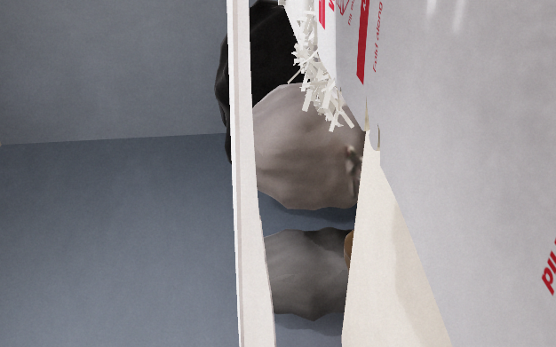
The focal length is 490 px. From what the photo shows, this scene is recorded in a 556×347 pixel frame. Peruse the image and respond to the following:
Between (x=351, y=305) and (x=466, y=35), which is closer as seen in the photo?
(x=466, y=35)

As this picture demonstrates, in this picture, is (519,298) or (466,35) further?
(466,35)

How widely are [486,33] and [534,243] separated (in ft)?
0.335

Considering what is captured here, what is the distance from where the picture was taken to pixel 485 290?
24.7 cm

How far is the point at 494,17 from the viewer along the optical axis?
22.5 centimetres

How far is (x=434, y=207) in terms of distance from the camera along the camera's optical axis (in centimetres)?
32.3

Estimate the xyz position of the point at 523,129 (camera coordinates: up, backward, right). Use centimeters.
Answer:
(1.8, -20.1, 10.0)

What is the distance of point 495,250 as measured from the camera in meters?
0.232

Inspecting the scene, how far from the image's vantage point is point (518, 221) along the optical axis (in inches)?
8.18

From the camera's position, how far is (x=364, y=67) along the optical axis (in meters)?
0.499

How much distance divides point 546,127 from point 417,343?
1.629 feet

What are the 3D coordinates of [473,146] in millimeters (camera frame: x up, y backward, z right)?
(14, -252, 100)

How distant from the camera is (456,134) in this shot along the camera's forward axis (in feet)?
0.903

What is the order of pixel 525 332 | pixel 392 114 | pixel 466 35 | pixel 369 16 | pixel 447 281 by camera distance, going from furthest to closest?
1. pixel 369 16
2. pixel 392 114
3. pixel 447 281
4. pixel 466 35
5. pixel 525 332

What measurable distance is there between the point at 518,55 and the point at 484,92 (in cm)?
3.5

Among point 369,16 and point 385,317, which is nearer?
point 369,16

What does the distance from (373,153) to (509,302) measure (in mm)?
552

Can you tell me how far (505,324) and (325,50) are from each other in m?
0.513

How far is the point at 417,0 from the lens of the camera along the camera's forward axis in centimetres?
33.7

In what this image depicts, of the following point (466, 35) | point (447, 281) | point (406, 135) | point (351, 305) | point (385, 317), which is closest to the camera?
point (466, 35)

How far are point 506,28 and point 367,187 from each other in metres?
0.605

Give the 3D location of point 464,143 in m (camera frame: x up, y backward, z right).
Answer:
(0.016, -0.265, 0.100)

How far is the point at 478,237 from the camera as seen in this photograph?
252 millimetres
